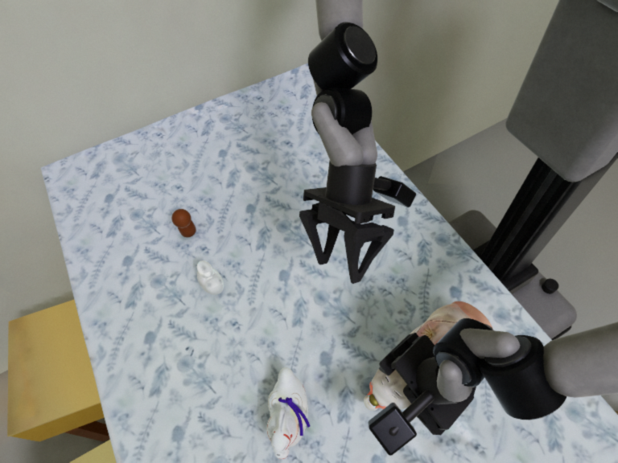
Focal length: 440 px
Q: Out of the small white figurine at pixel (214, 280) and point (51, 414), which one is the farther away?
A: point (51, 414)
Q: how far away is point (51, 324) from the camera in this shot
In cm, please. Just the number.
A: 112.0
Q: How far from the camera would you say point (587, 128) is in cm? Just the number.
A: 64.3
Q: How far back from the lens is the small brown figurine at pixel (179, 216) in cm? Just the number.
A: 81.5
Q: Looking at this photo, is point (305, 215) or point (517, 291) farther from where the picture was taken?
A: point (517, 291)
